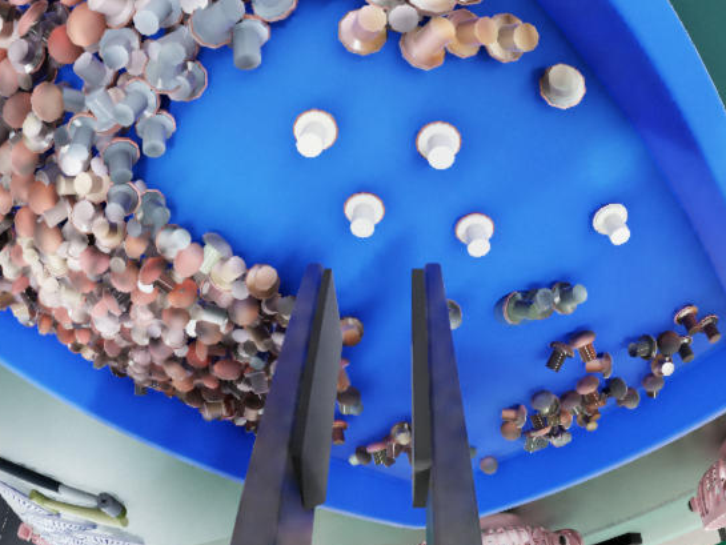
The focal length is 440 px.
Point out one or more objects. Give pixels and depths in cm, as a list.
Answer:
- fastener (366, 215): 12.4 cm

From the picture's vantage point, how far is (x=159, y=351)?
6.75 inches

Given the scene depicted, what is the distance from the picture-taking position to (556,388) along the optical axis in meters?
0.201

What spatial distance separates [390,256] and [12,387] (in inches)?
13.21

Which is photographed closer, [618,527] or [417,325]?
[417,325]

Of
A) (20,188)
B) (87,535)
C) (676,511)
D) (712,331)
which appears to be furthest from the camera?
(87,535)

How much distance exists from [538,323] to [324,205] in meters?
0.098

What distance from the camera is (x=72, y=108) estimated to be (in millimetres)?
103

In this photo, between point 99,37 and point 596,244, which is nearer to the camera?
point 99,37

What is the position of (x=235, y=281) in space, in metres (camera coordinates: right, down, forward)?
(-0.044, 0.003, 0.146)

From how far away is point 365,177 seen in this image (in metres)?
0.127

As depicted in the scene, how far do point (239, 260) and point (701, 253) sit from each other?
174 millimetres

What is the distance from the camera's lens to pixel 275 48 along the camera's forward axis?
10.2cm

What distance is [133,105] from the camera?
95 millimetres

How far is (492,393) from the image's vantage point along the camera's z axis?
0.671 feet

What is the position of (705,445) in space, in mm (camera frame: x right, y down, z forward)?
(298, 159, 284)

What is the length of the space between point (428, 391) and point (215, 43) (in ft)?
0.291

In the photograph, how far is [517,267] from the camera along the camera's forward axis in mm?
147
